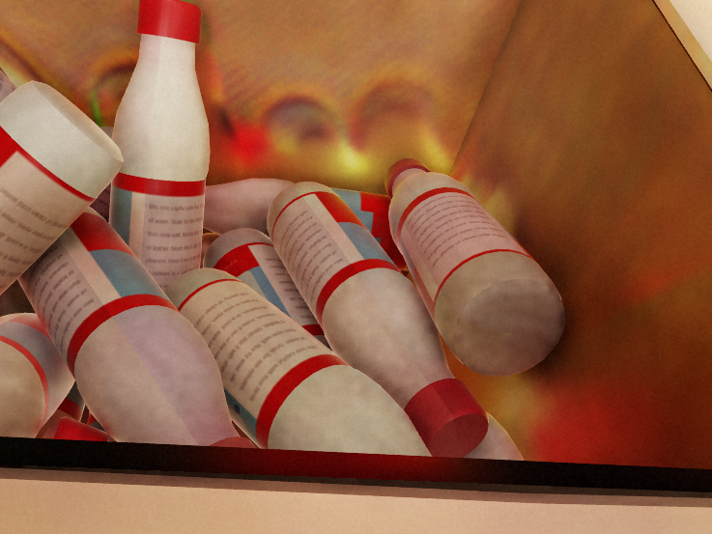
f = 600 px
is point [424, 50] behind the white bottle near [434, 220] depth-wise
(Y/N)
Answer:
Y
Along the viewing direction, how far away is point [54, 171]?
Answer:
~184 millimeters
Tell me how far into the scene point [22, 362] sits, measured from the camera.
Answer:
~160 millimeters
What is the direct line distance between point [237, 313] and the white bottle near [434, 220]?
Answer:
~81 millimeters
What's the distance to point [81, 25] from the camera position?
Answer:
~262 millimeters
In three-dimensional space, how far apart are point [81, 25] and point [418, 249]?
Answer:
~179 millimeters
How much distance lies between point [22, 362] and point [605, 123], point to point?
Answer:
~180 millimeters
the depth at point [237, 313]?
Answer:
~208 millimeters
